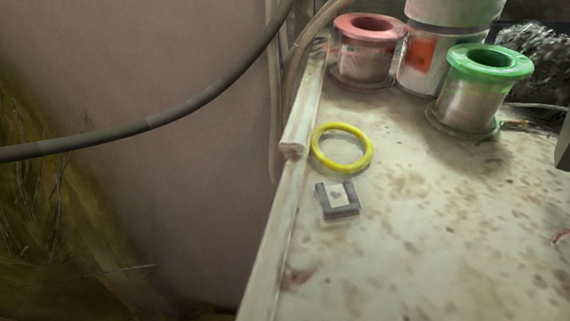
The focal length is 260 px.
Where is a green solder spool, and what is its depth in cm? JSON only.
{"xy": [484, 75], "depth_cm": 8.7}
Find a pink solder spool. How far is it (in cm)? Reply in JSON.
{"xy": [362, 33], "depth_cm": 11.1}
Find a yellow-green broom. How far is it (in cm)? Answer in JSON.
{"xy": [19, 216], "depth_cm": 20.0}
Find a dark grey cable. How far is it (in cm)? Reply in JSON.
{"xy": [173, 115], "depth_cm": 12.9}
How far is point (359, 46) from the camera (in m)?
0.116
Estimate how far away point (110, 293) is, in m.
0.307
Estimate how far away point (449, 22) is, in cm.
10.1
